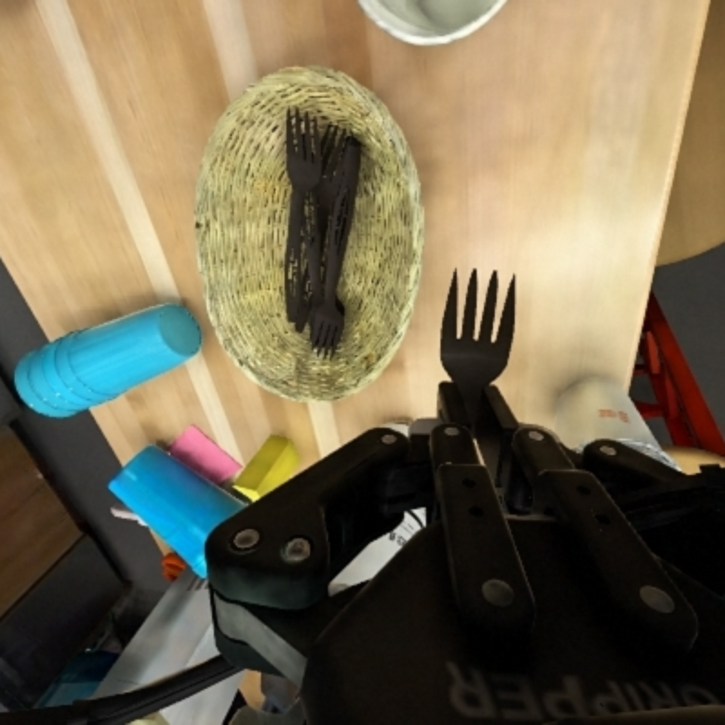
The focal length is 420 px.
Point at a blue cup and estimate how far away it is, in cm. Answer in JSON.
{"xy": [160, 341], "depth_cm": 36.5}
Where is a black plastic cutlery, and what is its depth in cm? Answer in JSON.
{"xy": [327, 312], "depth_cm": 34.4}
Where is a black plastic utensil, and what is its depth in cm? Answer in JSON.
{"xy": [484, 359], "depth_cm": 15.8}
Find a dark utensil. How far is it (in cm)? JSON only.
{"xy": [316, 265], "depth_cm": 32.1}
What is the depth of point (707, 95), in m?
0.378
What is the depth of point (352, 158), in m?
0.272
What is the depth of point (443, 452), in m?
0.112
